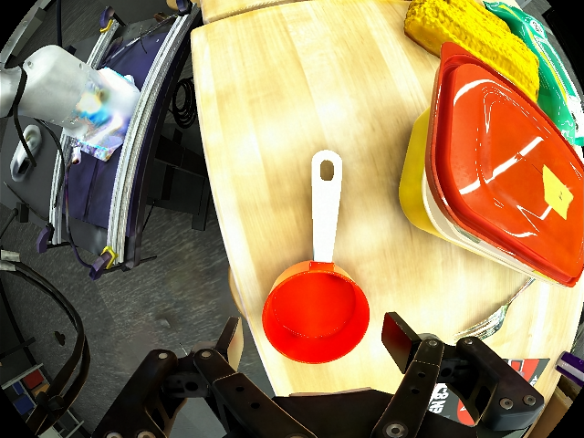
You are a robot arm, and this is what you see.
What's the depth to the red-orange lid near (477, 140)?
About 87 mm.
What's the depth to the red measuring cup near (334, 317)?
About 174 mm.
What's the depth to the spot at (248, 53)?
About 171 mm.
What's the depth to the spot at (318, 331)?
About 175 mm.
